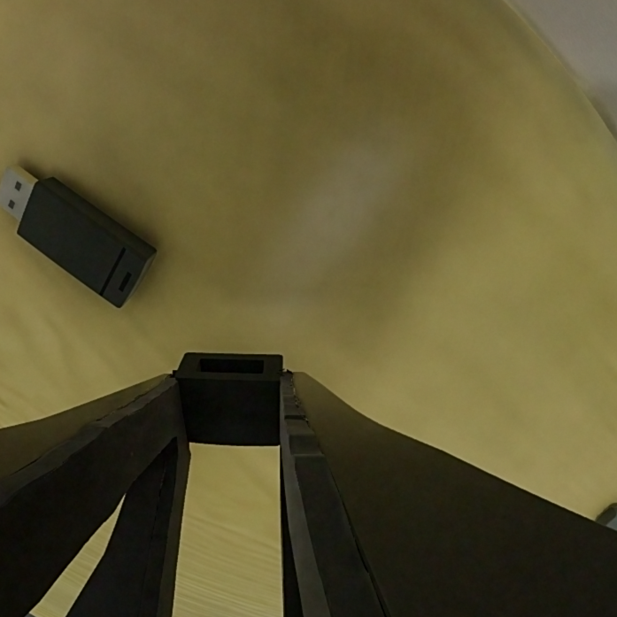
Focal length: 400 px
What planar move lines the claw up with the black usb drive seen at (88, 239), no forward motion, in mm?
Just 39 mm to the left and 27 mm up.

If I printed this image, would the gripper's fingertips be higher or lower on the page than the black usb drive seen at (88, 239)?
The gripper's fingertips are lower in the image.

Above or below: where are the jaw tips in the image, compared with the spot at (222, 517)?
The jaw tips appear above the spot at (222, 517) in the image.

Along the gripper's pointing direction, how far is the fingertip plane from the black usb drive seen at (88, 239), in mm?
The black usb drive seen at (88, 239) is 27 mm ahead.

